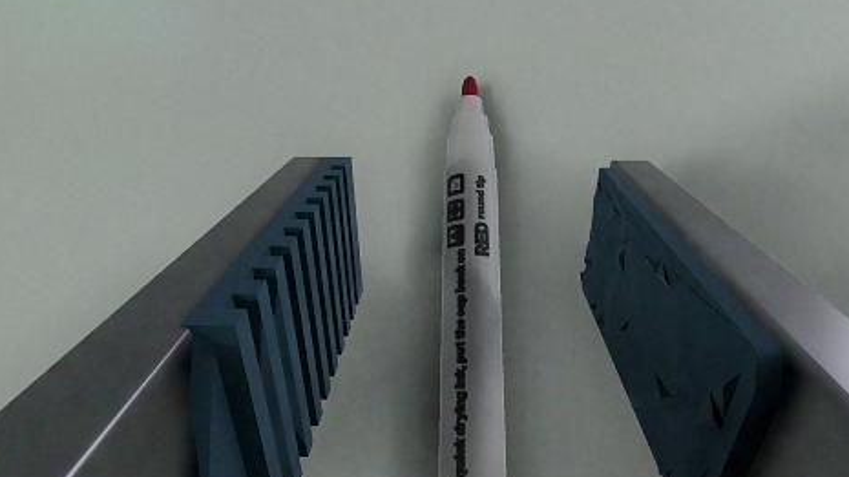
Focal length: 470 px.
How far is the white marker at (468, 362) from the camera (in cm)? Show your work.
Physical size ≈ 1.2 cm
Edges: (440, 362), (501, 362)
Size in the image = 501 - 440 = 61 px
Depth = focal length · physical size / size in the image = 470 · 1.2 / 61 = 9.2 cm
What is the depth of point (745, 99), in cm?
12.4
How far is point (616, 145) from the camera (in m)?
0.119
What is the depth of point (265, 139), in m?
0.119
